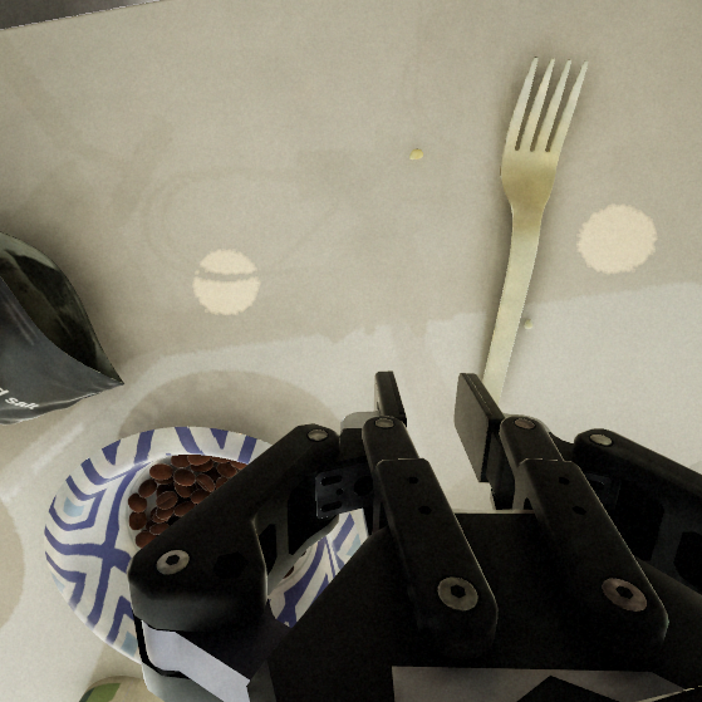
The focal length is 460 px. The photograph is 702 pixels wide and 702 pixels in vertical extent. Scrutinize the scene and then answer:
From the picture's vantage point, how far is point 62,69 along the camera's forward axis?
6.92 inches

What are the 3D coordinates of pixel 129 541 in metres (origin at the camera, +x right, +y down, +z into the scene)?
(-0.118, 0.102, 0.248)

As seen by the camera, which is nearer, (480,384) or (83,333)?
(480,384)

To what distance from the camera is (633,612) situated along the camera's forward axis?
0.224 ft

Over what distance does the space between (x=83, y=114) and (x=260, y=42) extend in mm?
78

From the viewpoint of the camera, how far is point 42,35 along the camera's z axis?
0.563 ft

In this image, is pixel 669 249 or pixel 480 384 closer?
pixel 480 384

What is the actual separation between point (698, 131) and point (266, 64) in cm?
17.7

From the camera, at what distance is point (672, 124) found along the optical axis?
0.186 m

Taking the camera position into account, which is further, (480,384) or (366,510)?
(480,384)

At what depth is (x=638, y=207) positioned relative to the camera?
0.647ft

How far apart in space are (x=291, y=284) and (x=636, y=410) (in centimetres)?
17.9

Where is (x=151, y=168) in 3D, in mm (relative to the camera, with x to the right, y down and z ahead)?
(-84, -77, 189)

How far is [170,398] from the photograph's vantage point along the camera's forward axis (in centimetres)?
22.6

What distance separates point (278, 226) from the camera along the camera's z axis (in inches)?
7.80

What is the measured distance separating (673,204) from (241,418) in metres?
0.218

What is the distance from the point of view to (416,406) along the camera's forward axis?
229mm
